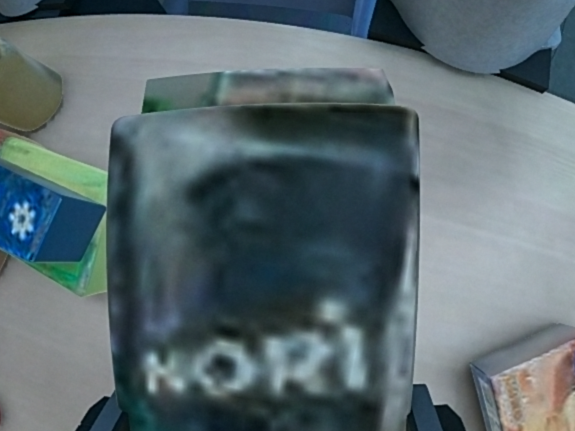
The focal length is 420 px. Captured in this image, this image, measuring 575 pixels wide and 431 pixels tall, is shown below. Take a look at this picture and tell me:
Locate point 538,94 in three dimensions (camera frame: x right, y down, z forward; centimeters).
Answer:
(22.7, -11.9, 32.6)

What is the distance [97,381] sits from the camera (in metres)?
0.341

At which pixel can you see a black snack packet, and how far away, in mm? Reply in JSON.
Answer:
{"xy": [226, 357], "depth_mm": 78}

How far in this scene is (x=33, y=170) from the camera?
0.915 feet

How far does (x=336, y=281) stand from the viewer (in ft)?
0.258

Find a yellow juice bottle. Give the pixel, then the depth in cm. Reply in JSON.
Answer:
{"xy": [28, 83], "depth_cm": 31.9}

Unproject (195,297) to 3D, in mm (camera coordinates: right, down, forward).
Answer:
(-18, 16, 80)

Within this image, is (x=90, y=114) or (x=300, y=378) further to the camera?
(x=90, y=114)

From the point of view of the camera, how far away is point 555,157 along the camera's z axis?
318 millimetres

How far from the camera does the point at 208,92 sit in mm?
103

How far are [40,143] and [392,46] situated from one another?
1.159 ft

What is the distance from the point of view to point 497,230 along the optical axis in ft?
1.042

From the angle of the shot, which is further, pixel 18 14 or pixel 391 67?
pixel 18 14

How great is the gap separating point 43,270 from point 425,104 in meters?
0.332

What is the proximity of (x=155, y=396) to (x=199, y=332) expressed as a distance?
0.018 m

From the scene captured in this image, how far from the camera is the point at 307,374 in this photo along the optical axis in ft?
0.252

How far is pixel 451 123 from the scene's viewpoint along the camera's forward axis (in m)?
0.332

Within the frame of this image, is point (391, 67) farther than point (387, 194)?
Yes
